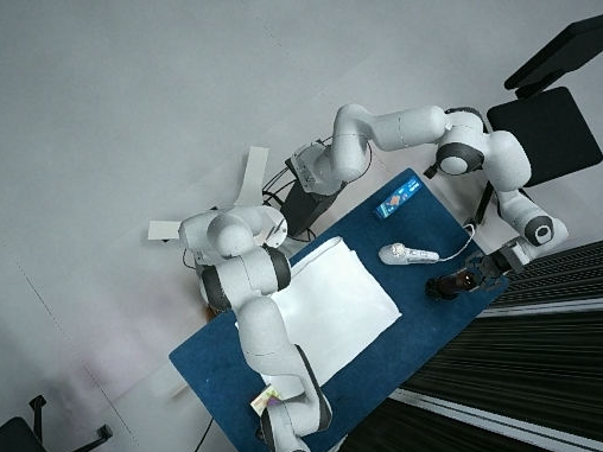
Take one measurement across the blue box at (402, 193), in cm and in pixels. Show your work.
Actual size ≈ 21.9 cm
Opposite edges: (377, 215), (418, 180)
Size in pixels = √((418 - 377)² + (215 - 180)²) = 54 px
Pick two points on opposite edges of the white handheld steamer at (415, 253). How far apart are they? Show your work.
Actual size ≈ 20.7 cm
Opposite edges: (378, 253), (437, 253)
Size in pixels = 437 - 378 = 59 px
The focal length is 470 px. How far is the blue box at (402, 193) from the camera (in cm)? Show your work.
Depth = focal length · actual size / size in pixels = 470 · 21.9 / 54 = 190.6 cm
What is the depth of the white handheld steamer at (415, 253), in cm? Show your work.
Depth = focal length · actual size / size in pixels = 470 · 20.7 / 59 = 164.9 cm
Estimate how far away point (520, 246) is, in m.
1.48
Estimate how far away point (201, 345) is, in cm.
165.5
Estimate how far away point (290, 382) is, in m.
1.64
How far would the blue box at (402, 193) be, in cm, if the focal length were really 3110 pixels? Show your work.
Depth = focal length · actual size / size in pixels = 3110 · 21.9 / 54 = 1261.3 cm
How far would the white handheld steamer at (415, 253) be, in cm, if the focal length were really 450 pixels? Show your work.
Depth = focal length · actual size / size in pixels = 450 · 20.7 / 59 = 157.9 cm
